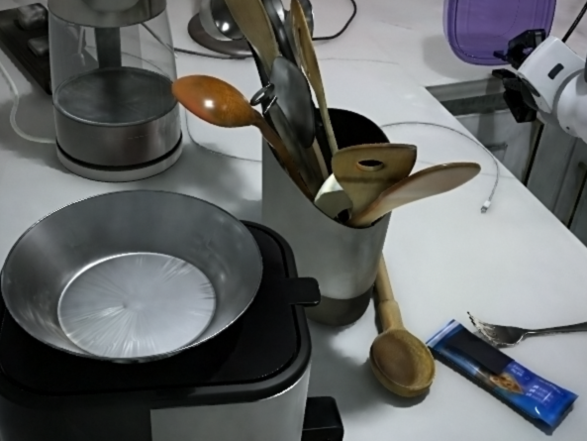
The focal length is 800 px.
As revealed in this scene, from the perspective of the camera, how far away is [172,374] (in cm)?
40.0

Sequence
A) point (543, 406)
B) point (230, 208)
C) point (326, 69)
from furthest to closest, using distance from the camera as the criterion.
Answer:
point (326, 69)
point (230, 208)
point (543, 406)

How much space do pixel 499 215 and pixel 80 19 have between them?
0.52 meters

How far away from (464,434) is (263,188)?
0.982 ft

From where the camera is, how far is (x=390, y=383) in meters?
0.71

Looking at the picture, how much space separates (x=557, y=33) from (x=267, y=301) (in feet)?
3.67

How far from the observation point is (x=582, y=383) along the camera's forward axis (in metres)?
0.75

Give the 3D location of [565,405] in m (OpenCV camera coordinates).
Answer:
(0.242, 0.164, 0.713)

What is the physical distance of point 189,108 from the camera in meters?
0.64

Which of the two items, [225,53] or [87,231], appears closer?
[87,231]

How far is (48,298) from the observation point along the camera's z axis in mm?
427

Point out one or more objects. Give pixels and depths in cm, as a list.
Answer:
- wooden spoon [389,364]: 74.3 cm
- blue packet [521,389]: 72.4 cm

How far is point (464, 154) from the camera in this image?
3.471 feet

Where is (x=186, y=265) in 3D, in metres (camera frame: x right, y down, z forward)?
(-0.062, 0.026, 0.463)

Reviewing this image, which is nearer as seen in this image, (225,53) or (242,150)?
(242,150)

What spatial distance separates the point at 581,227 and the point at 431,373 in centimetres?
98.2

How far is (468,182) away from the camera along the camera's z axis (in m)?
1.00

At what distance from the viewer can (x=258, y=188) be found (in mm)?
967
